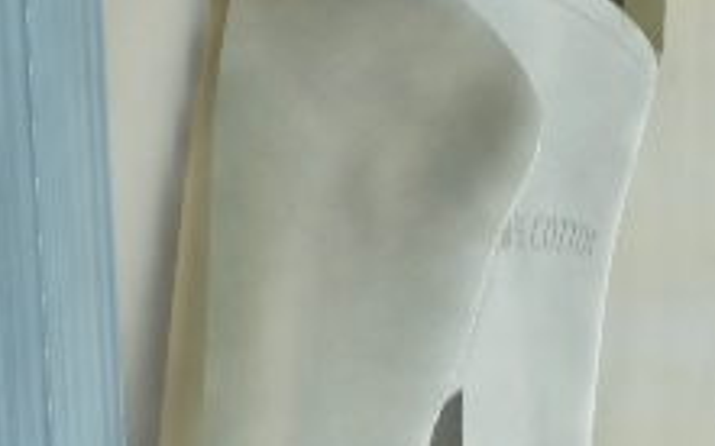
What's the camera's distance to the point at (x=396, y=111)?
The distance between the camera and the point at (x=396, y=111) comes out to 223 mm.
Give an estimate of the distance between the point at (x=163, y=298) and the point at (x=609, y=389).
Measured in 3D, the distance from the point at (x=163, y=298) to the point at (x=609, y=389) is 481 mm.
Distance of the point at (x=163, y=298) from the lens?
The range from the camera to the point at (x=163, y=298) is 191 mm.
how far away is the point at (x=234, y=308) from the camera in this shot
Measured from the camera, the point at (x=234, y=308) is 187 mm away.
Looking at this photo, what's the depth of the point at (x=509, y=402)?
Seen from the camera, the point at (x=509, y=402) lies at a depth of 411 mm.
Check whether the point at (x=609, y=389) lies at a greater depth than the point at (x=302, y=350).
Yes
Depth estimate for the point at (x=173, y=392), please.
The depth of the point at (x=173, y=392) is 189 mm.
